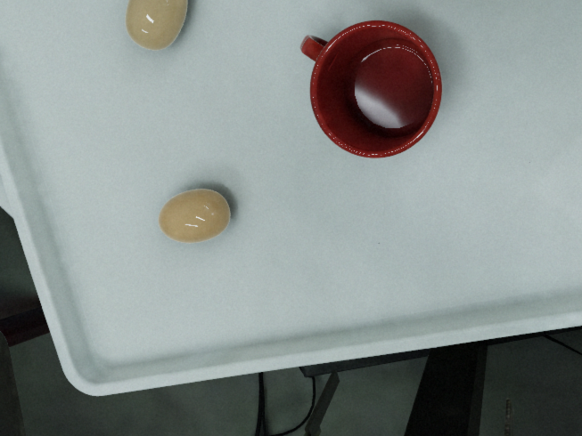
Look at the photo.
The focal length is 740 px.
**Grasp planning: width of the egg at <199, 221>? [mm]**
About 61 mm across.

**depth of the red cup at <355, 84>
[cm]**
Somewhere near 58.9 cm.

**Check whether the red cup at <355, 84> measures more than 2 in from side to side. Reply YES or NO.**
YES

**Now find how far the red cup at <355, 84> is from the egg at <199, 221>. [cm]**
roughly 16.7 cm

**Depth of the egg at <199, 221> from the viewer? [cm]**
60.5 cm or so.

